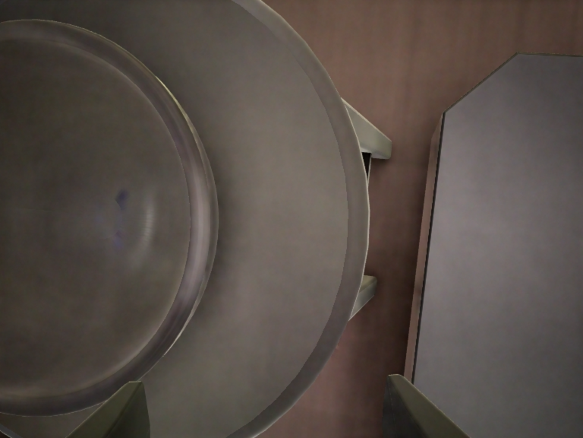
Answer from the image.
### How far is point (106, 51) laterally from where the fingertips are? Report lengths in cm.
5.4cm left

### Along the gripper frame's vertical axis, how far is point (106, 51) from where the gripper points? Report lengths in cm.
5.0cm up

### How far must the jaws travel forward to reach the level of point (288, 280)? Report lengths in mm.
approx. 120mm

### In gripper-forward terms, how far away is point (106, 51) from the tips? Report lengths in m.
approx. 0.112m

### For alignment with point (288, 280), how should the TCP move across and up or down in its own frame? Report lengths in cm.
0.8cm right, 4.8cm down

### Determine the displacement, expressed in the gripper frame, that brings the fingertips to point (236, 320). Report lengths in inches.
0.6in left, 2.6in down, 4.6in forward

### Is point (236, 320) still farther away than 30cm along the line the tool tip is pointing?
nope

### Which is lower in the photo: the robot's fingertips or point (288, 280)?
the robot's fingertips

